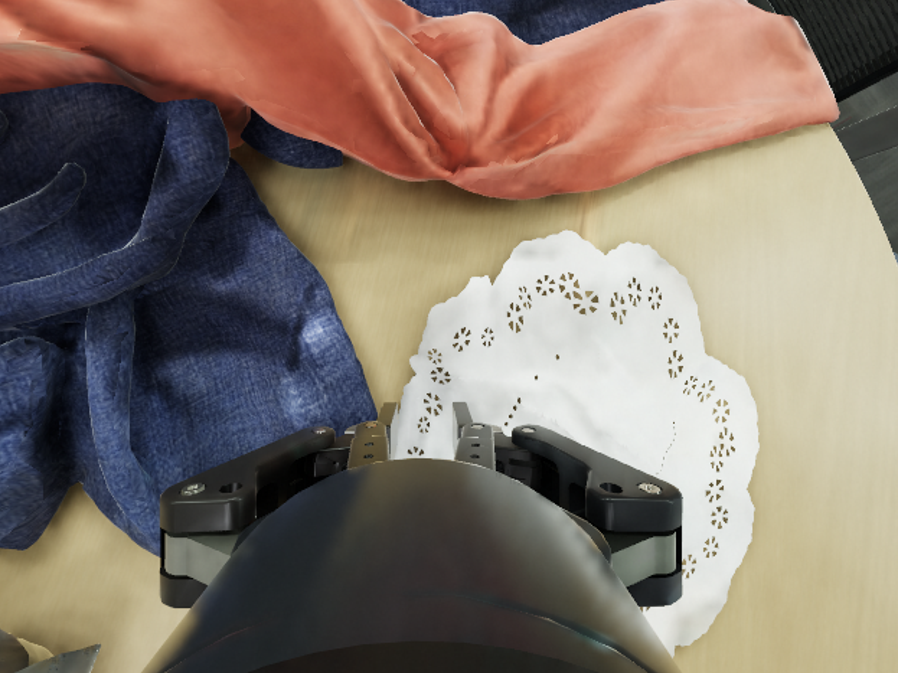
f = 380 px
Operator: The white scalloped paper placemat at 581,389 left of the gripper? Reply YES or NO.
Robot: NO
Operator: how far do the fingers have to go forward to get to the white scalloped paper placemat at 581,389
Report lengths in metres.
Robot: approximately 0.02 metres
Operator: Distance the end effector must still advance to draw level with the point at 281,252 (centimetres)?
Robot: approximately 2 centimetres
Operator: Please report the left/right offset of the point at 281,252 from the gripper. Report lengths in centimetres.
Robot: 8 centimetres to the left
